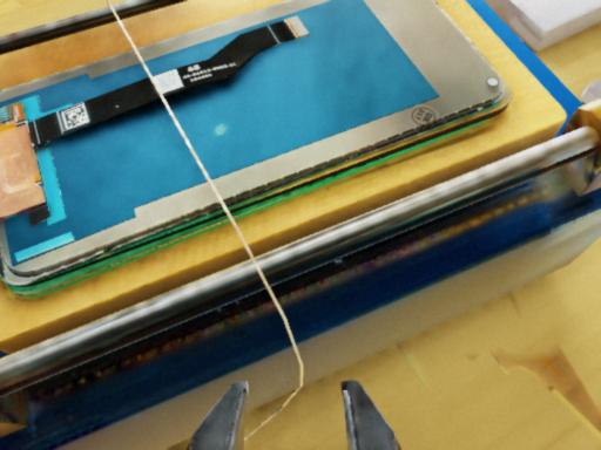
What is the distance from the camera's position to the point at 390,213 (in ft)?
0.471

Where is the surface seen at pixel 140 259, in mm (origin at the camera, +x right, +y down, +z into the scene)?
(-46, 10, 138)

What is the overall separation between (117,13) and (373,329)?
0.516 ft

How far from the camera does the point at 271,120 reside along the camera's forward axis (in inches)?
6.00

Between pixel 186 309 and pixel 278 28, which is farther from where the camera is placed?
pixel 278 28

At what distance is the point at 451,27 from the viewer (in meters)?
0.170

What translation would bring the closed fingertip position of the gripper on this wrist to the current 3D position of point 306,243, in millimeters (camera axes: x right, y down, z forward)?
(3, -33, 25)

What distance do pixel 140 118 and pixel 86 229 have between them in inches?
1.60

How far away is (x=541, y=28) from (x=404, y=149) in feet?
0.740

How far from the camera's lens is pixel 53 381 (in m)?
0.145

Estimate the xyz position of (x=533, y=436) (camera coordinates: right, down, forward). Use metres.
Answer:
(0.105, 0.095, 0.216)

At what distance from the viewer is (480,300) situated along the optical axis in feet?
0.728

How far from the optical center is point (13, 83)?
0.170 metres

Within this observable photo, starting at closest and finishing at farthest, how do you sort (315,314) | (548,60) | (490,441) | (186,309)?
1. (186,309)
2. (315,314)
3. (490,441)
4. (548,60)

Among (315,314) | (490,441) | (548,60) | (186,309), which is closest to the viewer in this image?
(186,309)

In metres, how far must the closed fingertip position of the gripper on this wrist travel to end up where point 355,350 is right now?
0.089

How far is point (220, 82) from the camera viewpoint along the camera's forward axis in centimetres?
16.0

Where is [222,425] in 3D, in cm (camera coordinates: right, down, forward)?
(-1.6, 4.1, 9.7)

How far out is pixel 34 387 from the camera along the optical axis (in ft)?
0.474

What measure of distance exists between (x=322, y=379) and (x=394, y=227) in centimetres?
11.3

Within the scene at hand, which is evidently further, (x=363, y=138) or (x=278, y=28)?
(x=278, y=28)

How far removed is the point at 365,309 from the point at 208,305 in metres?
0.052

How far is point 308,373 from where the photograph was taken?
0.648 feet

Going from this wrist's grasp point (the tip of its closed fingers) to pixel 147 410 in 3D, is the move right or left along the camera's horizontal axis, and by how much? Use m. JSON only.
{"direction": "left", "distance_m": 0.045}

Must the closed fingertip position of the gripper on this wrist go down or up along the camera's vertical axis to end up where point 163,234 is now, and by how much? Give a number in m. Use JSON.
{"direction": "up", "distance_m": 0.035}

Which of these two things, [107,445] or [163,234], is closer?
[163,234]

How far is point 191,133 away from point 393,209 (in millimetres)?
67
